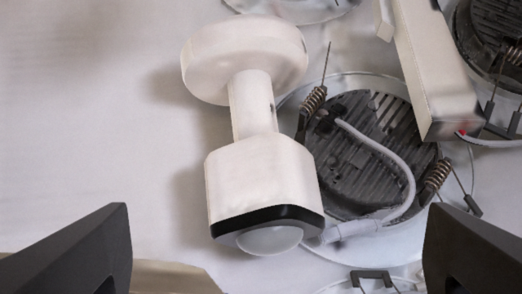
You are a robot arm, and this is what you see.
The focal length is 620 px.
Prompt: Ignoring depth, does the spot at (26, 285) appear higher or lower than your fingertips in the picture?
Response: lower

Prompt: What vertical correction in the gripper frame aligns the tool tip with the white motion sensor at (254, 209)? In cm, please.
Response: down: 8.3

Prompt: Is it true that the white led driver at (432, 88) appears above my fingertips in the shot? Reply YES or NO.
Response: YES

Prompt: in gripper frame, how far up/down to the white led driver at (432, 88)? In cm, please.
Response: down: 4.8

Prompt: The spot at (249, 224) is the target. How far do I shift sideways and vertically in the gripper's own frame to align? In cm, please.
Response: left: 0.8, then down: 8.9

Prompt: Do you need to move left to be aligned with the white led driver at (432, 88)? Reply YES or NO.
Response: NO

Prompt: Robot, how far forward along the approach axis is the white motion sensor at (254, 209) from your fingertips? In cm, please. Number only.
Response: 12.9

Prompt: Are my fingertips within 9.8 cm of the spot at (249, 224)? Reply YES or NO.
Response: NO

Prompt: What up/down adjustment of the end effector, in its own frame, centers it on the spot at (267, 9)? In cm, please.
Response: down: 4.0

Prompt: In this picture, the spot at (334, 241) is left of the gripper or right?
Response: right

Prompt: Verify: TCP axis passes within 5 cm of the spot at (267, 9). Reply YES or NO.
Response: YES

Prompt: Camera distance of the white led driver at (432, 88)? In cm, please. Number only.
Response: 30.1

